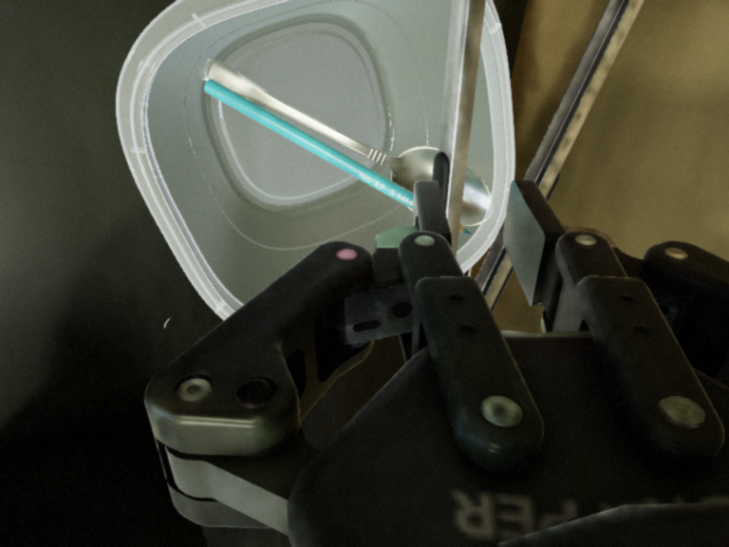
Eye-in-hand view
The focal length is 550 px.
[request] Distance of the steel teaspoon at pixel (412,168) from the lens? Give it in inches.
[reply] Maybe 11.1 in.
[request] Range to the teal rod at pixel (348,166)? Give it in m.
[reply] 0.272 m from the camera.
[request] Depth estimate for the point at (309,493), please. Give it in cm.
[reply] About 7.3 cm.
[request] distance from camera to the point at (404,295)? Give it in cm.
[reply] That's 12.5 cm.
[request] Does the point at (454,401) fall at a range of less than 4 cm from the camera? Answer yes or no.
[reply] no
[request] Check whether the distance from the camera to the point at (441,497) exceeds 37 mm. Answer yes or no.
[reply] yes
